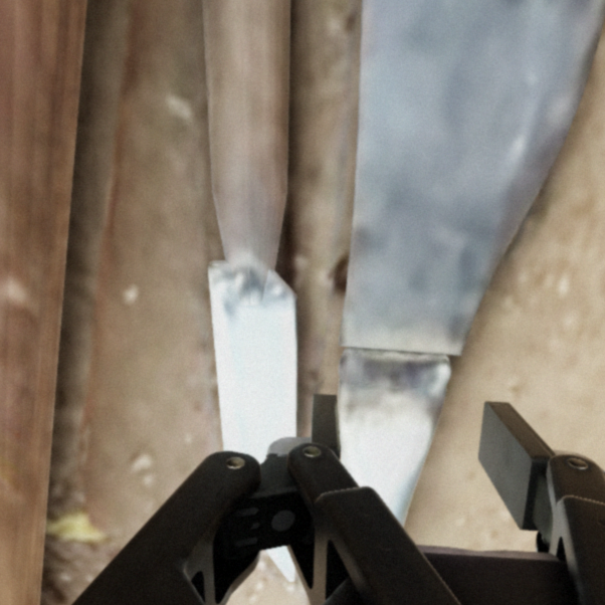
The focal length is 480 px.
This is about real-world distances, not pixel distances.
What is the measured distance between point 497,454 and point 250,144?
0.121 meters

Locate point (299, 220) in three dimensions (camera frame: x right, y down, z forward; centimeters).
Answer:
(-0.1, -3.0, 17.4)

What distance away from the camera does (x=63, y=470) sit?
21.8 cm

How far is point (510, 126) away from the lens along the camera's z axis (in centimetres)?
14.6

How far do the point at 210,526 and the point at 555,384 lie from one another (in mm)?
163

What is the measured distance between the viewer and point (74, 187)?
0.163 m

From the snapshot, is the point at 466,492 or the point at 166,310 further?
the point at 466,492

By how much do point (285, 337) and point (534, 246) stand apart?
0.097 m

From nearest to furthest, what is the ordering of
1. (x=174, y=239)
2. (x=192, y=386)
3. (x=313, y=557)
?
(x=313, y=557)
(x=174, y=239)
(x=192, y=386)

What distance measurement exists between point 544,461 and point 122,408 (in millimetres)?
161

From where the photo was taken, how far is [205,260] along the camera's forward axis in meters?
0.180

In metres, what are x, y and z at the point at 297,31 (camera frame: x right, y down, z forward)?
(-0.001, -0.085, 0.150)

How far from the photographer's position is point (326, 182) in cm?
16.7

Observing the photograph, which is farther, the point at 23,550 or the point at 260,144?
the point at 23,550

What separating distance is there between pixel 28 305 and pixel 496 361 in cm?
17.0

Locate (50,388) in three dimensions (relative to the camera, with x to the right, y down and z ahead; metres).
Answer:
(-0.089, 0.030, 0.166)

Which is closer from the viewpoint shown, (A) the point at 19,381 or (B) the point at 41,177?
(B) the point at 41,177

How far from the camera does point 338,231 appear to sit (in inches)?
6.78

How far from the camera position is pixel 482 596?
8.0 cm

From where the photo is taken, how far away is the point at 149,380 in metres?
0.196

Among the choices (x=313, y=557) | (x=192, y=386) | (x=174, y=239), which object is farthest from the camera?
(x=192, y=386)

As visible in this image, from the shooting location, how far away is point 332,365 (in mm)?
195

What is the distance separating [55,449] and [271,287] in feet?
0.431
